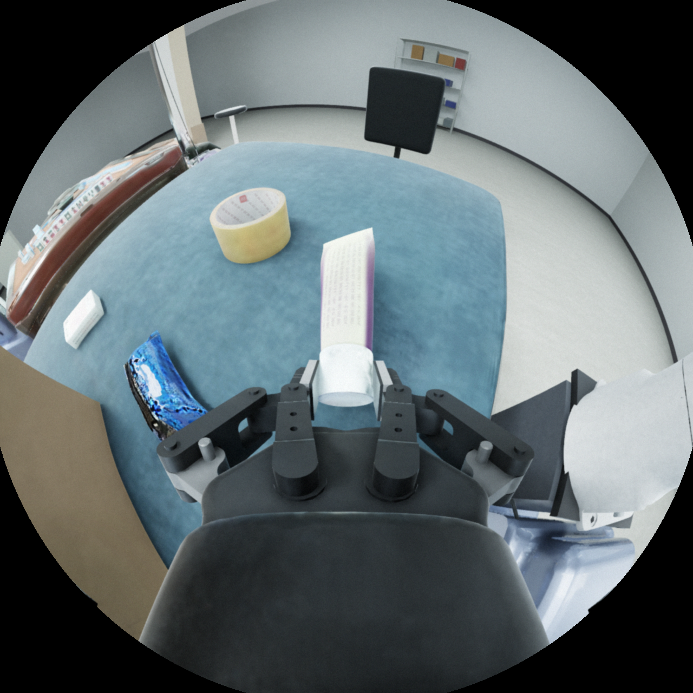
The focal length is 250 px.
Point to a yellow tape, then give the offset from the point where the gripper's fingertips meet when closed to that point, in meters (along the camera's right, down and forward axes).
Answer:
[254, 229], offset (-0.094, -0.139, 0.069)

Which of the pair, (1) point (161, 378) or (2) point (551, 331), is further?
(2) point (551, 331)

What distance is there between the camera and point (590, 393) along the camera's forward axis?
185mm

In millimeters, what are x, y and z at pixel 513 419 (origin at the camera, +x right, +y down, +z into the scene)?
(245, 107, 297)

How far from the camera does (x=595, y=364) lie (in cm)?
105.9

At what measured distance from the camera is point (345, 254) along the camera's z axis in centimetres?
19.0

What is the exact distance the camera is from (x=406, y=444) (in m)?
0.066

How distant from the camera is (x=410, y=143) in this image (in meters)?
0.858

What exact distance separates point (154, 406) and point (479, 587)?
0.705 feet

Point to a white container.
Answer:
[354, 324]

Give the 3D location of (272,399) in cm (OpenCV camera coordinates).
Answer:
(-3.5, 2.5, 11.3)

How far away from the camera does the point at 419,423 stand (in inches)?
4.30

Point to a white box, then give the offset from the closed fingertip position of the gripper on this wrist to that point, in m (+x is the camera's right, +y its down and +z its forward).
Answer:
[87,319], offset (-0.348, -0.057, 0.049)

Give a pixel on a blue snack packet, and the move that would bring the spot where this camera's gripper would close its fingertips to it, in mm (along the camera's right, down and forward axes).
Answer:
(152, 380), offset (-159, 8, 6)

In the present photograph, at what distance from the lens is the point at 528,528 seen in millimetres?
178

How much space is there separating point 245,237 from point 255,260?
3.5 cm

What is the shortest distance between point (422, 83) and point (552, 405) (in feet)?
3.974

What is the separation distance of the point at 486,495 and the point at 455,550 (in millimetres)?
45

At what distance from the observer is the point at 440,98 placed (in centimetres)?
61.1

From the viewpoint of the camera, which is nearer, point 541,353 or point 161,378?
point 161,378
